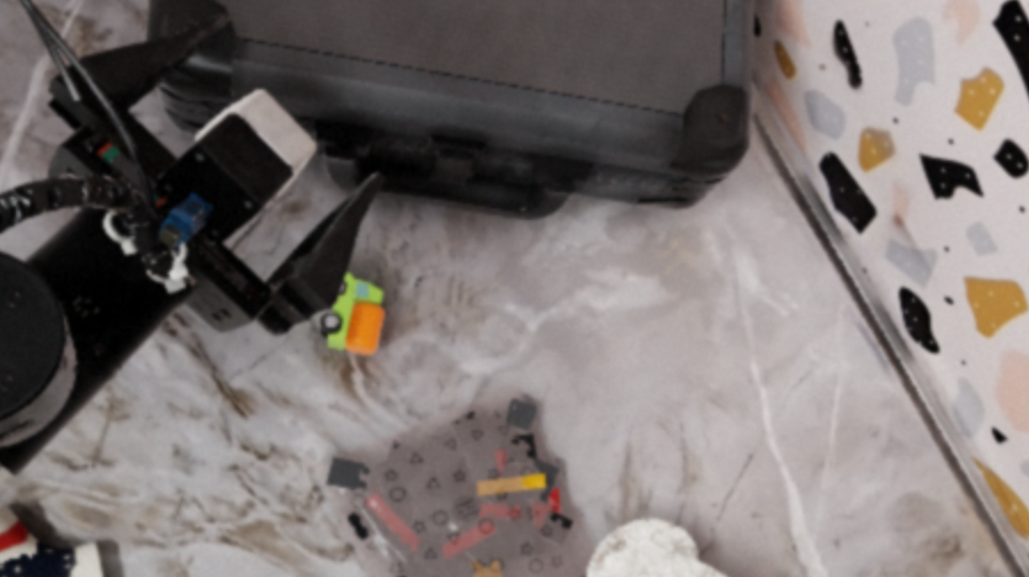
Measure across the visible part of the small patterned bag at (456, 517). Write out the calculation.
Real size ≈ 12.6 cm
Edges: (360, 558), (561, 474)
Size in pixels = √((561 − 360)² + (558 − 474)²) = 218 px
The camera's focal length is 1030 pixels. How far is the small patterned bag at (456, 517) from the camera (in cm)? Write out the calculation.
Distance = focal length × real size ÷ size in pixels = 1030 × 12.6 ÷ 218 = 59.5 cm
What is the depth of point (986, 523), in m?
0.717
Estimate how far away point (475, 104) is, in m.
0.559
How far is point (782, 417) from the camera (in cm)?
67.0
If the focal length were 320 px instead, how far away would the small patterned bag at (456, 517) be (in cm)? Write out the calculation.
Distance = focal length × real size ÷ size in pixels = 320 × 12.6 ÷ 218 = 18.5 cm
